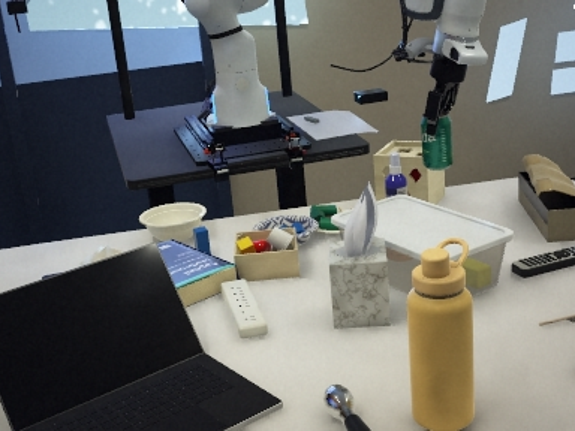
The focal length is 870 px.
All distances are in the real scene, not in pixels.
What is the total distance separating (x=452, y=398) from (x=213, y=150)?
3.508 feet

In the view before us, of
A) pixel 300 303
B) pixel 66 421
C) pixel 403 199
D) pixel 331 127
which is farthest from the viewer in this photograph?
pixel 331 127

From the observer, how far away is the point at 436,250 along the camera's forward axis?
3.823ft

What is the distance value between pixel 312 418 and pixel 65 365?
399mm

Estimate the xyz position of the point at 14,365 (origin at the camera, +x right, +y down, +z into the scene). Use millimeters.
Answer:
(-419, 230, 1325)

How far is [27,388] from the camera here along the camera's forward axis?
4.338 feet

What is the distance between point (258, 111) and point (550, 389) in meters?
1.196

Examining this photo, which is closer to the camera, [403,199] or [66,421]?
[66,421]

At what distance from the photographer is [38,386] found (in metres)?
1.330

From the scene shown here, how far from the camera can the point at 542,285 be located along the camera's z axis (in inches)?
64.48

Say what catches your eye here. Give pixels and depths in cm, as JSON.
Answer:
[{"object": "brown box", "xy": [568, 219], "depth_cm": 180.7}, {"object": "green soda can", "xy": [436, 147], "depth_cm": 188.8}, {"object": "yellow water bottle", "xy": [443, 307], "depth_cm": 115.2}, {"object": "remote", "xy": [565, 259], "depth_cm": 169.2}, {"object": "tissue box", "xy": [360, 250], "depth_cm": 151.7}]

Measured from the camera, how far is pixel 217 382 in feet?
4.520

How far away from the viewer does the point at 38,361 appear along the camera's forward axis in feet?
4.410

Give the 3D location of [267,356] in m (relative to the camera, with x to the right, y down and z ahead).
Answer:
(-0.034, 0.239, 1.468)

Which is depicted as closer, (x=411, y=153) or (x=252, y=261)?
(x=252, y=261)

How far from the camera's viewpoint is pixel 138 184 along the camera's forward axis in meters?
2.091

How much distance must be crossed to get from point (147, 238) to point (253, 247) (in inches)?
14.79

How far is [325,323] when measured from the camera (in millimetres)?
1564
